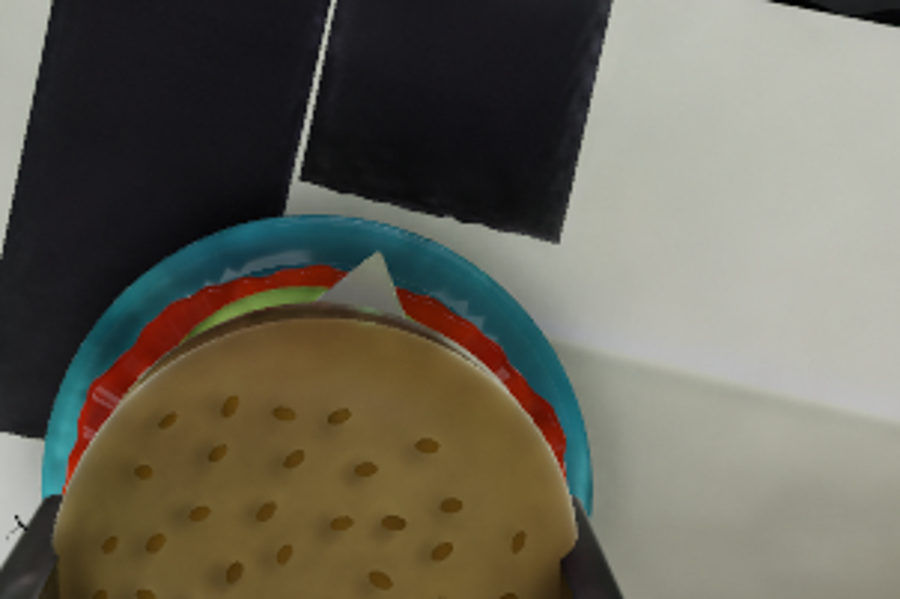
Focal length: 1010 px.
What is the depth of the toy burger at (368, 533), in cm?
12.1
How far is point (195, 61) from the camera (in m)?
0.185
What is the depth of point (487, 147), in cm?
18.6
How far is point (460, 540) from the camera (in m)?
0.116
